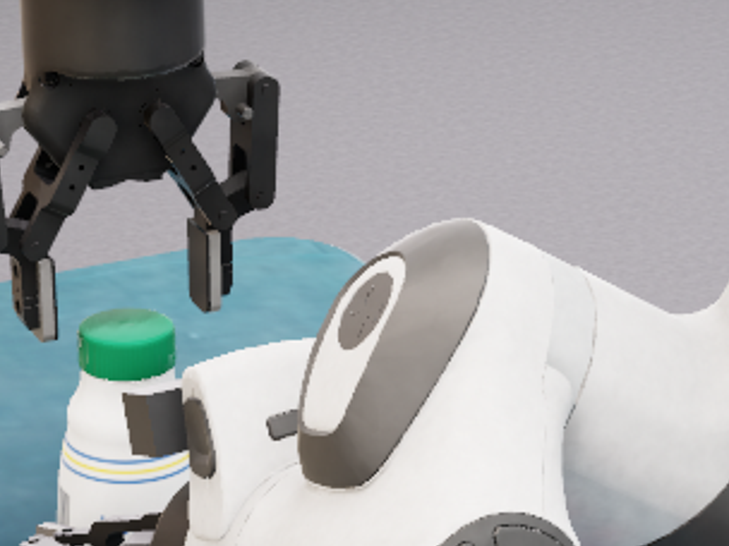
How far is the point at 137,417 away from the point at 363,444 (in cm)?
13.9

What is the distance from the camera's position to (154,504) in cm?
122.0

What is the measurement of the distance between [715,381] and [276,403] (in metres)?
0.169

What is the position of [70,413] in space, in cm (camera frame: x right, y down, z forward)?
(-12.6, 6.0, 122.6)

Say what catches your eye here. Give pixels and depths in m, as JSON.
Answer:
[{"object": "green cap", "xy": [118, 346], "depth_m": 1.201}]

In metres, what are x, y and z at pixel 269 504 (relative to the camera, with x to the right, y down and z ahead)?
(-0.035, 0.086, 1.059)

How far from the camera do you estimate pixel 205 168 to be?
1.192 m

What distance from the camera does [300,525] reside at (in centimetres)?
102.3

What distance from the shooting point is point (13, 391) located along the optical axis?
63.31 inches

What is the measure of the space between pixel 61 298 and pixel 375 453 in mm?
761

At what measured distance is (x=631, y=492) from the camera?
1.032 metres

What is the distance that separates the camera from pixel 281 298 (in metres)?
1.734

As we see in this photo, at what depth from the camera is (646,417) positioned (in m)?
1.025

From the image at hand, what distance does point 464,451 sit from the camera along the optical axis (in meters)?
0.979
